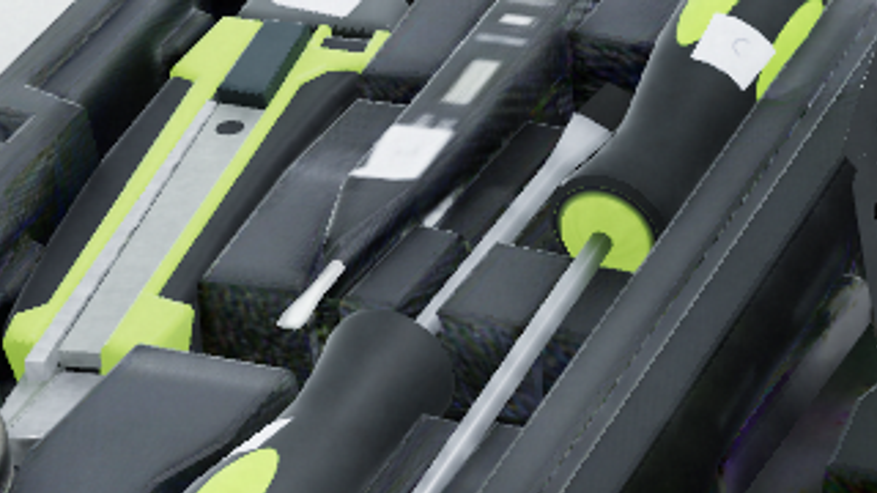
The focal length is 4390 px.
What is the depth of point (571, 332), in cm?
76.6
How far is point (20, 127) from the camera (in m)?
0.81
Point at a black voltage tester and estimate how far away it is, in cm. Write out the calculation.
Location: (393, 173)
Opposite edges: (392, 124), (465, 187)
Size in pixels = sqrt((465 - 392)^2 + (187 - 124)^2) = 96 px
Actual size ≈ 1.8 cm
Distance from the camera = focal length * actual size / size in pixels = 4390 * 1.8 / 96 = 82.3 cm
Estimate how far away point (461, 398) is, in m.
0.78
